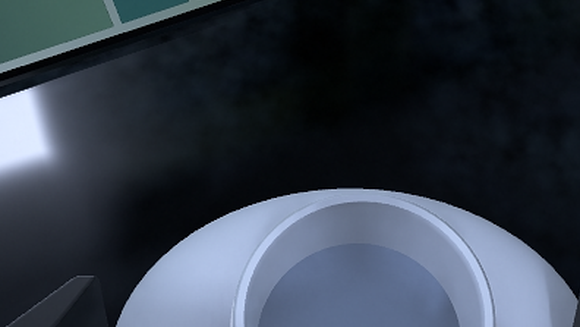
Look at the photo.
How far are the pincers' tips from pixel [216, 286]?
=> 2.3 centimetres
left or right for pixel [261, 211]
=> left
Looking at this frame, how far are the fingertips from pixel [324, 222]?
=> 1.3 centimetres
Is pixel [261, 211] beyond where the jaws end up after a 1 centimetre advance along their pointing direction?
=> yep
